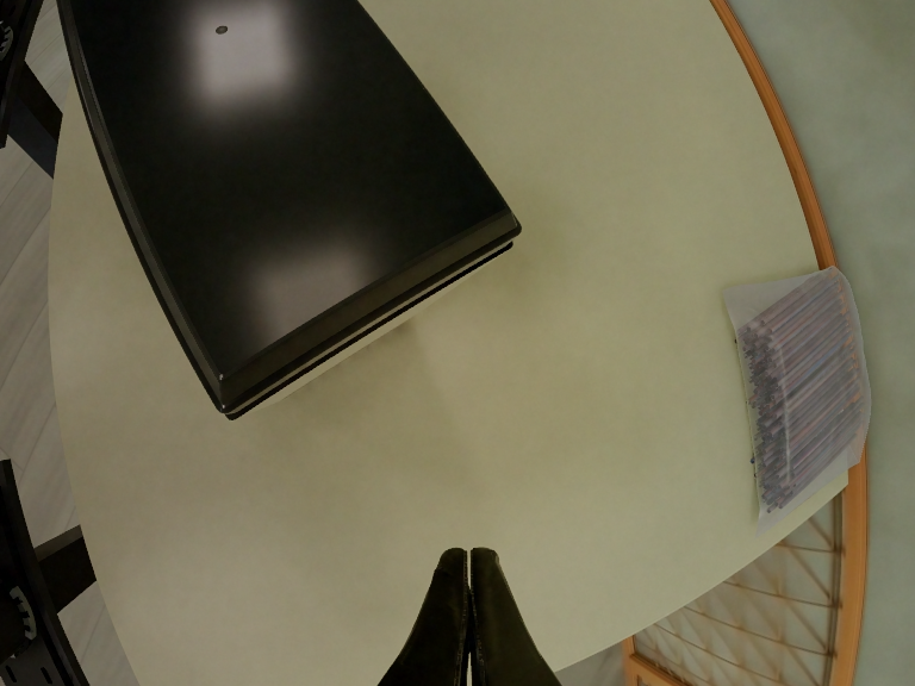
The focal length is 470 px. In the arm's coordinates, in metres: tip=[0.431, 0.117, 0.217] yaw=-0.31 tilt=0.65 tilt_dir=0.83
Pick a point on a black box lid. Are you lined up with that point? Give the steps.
Black box lid: at (290, 142)
Going straight down, the gripper lands at: (368, 456)
Offset right in the image: about -0.044 m
Offset up in the image: about 0.111 m
Image right, in the arm's axes = (cos(yaw), sin(yaw)) = (cos(-0.31), sin(-0.31)) = (0.952, -0.305)
Image up, in the arm's axes = (-sin(yaw), cos(yaw)) = (0.305, 0.952)
Move = offset right * image right + offset up * image up = -0.044 * (0.952, -0.305) + 0.111 * (0.305, 0.952) = (-0.008, 0.119) m
Target = tip + move = (0.431, 0.117) + (-0.008, 0.119) = (0.423, 0.236) m
Length of the move = sqrt((-0.008)^2 + 0.119^2) = 0.119 m
Lined up (within 0.02 m)? 0.119 >= 0.02, so no
